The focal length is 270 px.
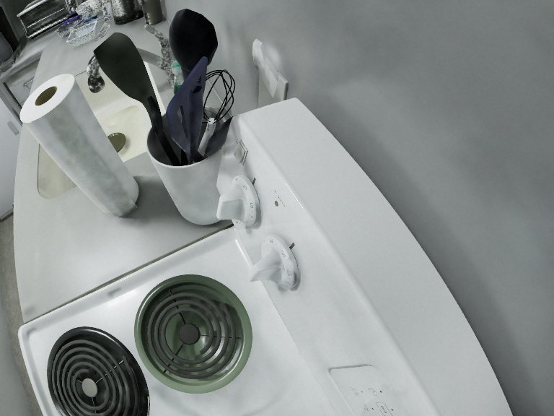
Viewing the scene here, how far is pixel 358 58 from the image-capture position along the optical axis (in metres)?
0.192

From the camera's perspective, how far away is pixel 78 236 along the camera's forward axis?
0.450m

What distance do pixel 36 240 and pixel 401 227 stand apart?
686 mm

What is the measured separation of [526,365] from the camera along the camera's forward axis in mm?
127

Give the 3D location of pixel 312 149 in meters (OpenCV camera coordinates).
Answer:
(0.032, -0.053, 0.236)

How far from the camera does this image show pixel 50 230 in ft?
1.466

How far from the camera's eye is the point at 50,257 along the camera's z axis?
42.2cm

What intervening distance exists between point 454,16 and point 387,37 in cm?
5.8

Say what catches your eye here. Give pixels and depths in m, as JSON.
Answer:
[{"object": "white paper towel roll", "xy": [86, 147], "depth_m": 0.312}, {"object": "dark green spatula", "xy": [116, 48], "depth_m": 0.283}, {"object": "whisk", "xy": [210, 129], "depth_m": 0.356}]

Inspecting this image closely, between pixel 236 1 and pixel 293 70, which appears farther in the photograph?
pixel 236 1

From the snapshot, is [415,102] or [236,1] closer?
[415,102]

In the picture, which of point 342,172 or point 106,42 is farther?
point 106,42

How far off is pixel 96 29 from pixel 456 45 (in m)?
1.330

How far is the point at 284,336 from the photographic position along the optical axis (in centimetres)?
41.1

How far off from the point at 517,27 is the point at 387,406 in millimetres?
282

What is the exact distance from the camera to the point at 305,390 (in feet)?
1.218

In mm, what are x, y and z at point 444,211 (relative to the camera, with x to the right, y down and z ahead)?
(130, 3, 182)

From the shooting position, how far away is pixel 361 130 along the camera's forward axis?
234 millimetres
